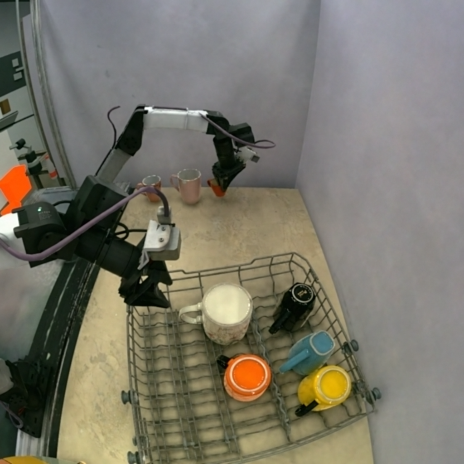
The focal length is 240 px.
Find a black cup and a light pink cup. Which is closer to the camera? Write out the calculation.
Black cup: at (298, 300), depth ≈ 47.0 cm
Light pink cup: at (188, 179), depth ≈ 88.0 cm
Compare the depths: 47.0 < 88.0
Closer: black cup
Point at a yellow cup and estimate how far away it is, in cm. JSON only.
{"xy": [332, 382], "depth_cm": 36.8}
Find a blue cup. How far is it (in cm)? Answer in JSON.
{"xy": [313, 350], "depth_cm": 40.0}
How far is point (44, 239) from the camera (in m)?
0.228
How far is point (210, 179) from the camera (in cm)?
86.8
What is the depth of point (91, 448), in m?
0.298
